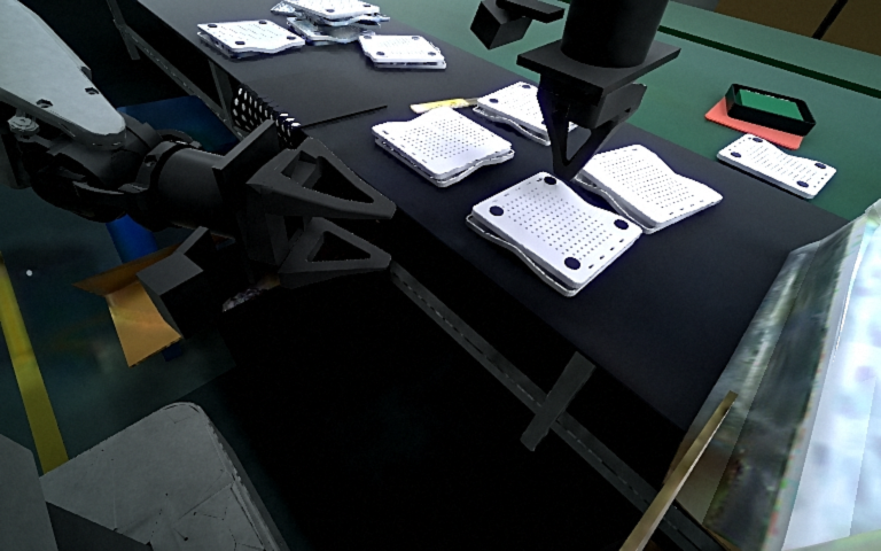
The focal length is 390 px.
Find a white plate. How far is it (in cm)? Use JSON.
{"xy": [527, 212], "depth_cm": 31.5}
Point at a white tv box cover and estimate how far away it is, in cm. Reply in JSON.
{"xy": [749, 153], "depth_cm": 47.0}
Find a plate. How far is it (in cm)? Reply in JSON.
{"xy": [450, 132], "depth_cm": 39.5}
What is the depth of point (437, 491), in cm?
84.3
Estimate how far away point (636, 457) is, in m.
0.938
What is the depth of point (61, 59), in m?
0.265
